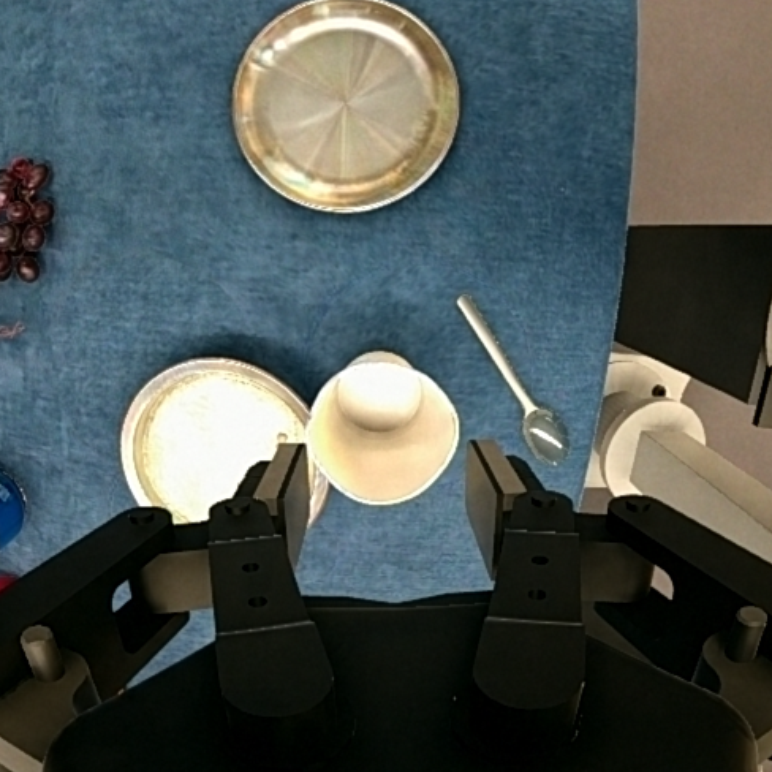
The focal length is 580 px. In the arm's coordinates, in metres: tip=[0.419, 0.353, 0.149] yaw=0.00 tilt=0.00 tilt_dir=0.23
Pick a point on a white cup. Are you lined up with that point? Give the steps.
White cup: at (383, 408)
Spot straight below the gripper: (380, 365)
Offset right in the picture ~ 0.002 m
Offset up in the picture ~ -0.046 m
Picture right, in the arm's axes = (cos(yaw), sin(yaw)) = (cos(0.00), sin(0.00)) = (1.000, 0.000)
Picture up, in the arm's axes = (-sin(yaw), cos(yaw)) = (0.000, 1.000)
Move = offset right * picture right + offset up * picture up = 0.002 * (1.000, 0.000) + (-0.046) * (0.000, 1.000) = (0.002, -0.046) m
Target = tip + move = (0.419, 0.353) + (0.002, -0.046) = (0.421, 0.307) m
Length of the move = sqrt(0.002**2 + (-0.046)**2) = 0.046 m
Lined up (within 0.02 m)? 0.046 >= 0.02, so no
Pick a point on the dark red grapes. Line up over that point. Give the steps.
Dark red grapes: at (8, 239)
Spot straight below the gripper: (380, 365)
Offset right in the picture ~ -0.241 m
Offset up in the picture ~ 0.074 m
Picture right, in the arm's axes = (cos(yaw), sin(yaw)) = (cos(0.00), sin(0.00)) = (1.000, 0.000)
Picture up, in the arm's axes = (-sin(yaw), cos(yaw)) = (0.000, 1.000)
Move = offset right * picture right + offset up * picture up = -0.241 * (1.000, 0.000) + 0.074 * (0.000, 1.000) = (-0.241, 0.074) m
Target = tip + move = (0.419, 0.353) + (-0.241, 0.074) = (0.178, 0.427) m
Length of the move = sqrt((-0.241)**2 + 0.074**2) = 0.252 m
Lined up before the move (within 0.02 m)? 0.252 >= 0.02, so no
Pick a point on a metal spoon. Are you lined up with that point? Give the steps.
Metal spoon: at (552, 446)
Spot straight below the gripper: (380, 365)
Offset right in the picture ~ 0.117 m
Offset up in the picture ~ -0.079 m
Picture right, in the arm's axes = (cos(yaw), sin(yaw)) = (cos(0.00), sin(0.00)) = (1.000, 0.000)
Picture up, in the arm's axes = (-sin(yaw), cos(yaw)) = (0.000, 1.000)
Move = offset right * picture right + offset up * picture up = 0.117 * (1.000, 0.000) + (-0.079) * (0.000, 1.000) = (0.117, -0.079) m
Target = tip + move = (0.419, 0.353) + (0.117, -0.079) = (0.536, 0.274) m
Length of the move = sqrt(0.117**2 + (-0.079)**2) = 0.141 m
Lined up (within 0.02 m)? 0.141 >= 0.02, so no
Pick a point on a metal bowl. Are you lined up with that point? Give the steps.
Metal bowl: at (141, 488)
Spot straight below the gripper: (380, 365)
Offset right in the picture ~ -0.156 m
Offset up in the picture ~ -0.090 m
Picture right, in the arm's axes = (cos(yaw), sin(yaw)) = (cos(0.00), sin(0.00)) = (1.000, 0.000)
Picture up, in the arm's axes = (-sin(yaw), cos(yaw)) = (0.000, 1.000)
Move = offset right * picture right + offset up * picture up = -0.156 * (1.000, 0.000) + (-0.090) * (0.000, 1.000) = (-0.156, -0.090) m
Target = tip + move = (0.419, 0.353) + (-0.156, -0.090) = (0.263, 0.263) m
Length of the move = sqrt((-0.156)**2 + (-0.090)**2) = 0.180 m
Lined up (within 0.02 m)? 0.180 >= 0.02, so no
